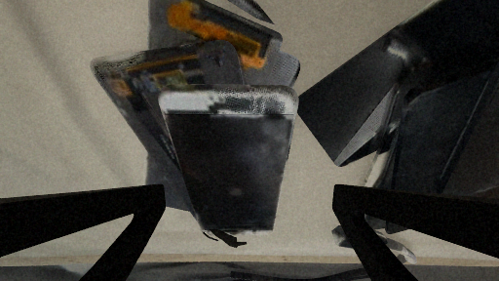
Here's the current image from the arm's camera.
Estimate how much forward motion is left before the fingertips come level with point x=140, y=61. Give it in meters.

0.005 m

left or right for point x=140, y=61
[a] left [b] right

[a]

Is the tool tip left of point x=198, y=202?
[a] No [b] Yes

[a]

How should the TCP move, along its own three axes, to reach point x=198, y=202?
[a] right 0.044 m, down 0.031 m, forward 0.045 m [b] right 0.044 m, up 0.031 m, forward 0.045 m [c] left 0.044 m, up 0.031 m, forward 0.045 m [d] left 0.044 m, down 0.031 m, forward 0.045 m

[d]

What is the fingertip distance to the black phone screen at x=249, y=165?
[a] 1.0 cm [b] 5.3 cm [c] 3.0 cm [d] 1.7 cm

[c]

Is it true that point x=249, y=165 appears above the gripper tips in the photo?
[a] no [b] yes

[b]

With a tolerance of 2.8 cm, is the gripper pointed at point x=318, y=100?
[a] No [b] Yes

[a]

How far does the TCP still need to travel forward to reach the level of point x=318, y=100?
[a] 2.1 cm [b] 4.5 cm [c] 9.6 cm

[a]

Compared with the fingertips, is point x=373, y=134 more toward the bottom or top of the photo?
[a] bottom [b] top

[b]

